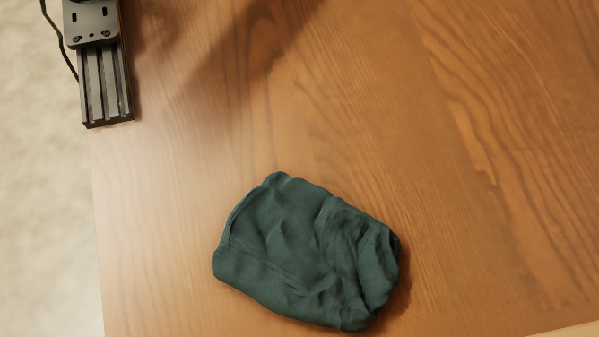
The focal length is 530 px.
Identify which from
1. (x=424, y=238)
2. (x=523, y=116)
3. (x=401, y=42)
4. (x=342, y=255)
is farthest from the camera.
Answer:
(x=401, y=42)

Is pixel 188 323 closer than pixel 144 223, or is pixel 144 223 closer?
pixel 188 323

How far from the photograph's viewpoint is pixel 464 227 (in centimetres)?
60.3

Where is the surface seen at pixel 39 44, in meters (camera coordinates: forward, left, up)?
(1.645, 0.816, 0.389)

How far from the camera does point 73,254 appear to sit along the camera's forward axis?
1.365 m

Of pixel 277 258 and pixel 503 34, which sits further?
pixel 503 34

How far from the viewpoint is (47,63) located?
161.5 centimetres

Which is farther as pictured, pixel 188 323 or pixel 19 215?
pixel 19 215

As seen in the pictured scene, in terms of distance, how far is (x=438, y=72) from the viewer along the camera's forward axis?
689 mm

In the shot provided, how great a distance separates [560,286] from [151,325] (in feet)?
1.451

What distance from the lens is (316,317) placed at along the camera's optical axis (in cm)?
53.9

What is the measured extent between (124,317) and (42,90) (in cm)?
122.5

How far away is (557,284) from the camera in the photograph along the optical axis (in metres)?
0.575

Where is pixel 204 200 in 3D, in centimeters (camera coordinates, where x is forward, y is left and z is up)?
(62.4, 11.2, -3.8)

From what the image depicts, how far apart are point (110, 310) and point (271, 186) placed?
22.3 centimetres

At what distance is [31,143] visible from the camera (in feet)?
4.925

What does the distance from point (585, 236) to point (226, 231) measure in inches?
15.65

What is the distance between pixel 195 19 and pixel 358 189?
0.333 metres

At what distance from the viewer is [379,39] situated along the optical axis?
0.712 meters

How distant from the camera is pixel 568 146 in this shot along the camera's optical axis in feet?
2.103

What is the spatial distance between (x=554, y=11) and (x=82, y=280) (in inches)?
47.06

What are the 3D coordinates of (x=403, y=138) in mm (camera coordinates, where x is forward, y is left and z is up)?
(651, -127, 37)

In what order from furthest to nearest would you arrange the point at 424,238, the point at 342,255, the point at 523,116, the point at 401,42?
the point at 401,42, the point at 523,116, the point at 424,238, the point at 342,255
